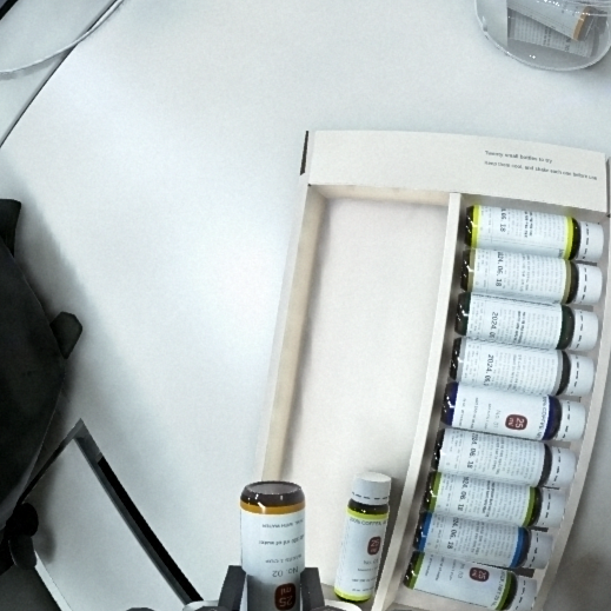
The camera sees the small white bottle at 274,551 at a depth of 14cm.
The 3D distance between point 406,151 and the small white bottle at 274,551 comes to 21cm.
distance from point 440,28 to point 598,161 is roughly 15cm
The depth of point 80,479 is 33cm.
